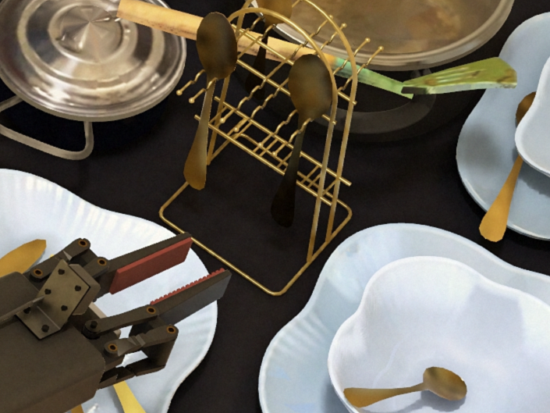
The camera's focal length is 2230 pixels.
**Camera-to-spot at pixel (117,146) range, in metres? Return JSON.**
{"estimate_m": 1.72}

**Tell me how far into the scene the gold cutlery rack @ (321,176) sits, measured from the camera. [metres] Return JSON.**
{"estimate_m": 1.61}

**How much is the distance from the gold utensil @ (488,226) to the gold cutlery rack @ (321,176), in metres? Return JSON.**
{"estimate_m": 0.16}

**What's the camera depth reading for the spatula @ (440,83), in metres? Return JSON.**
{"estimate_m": 1.66}

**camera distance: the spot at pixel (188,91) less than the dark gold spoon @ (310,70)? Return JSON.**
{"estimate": false}

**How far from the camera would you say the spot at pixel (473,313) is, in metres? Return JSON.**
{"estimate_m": 1.64}

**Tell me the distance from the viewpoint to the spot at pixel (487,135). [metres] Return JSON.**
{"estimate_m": 1.79}

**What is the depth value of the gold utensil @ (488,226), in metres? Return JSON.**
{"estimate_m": 1.71}

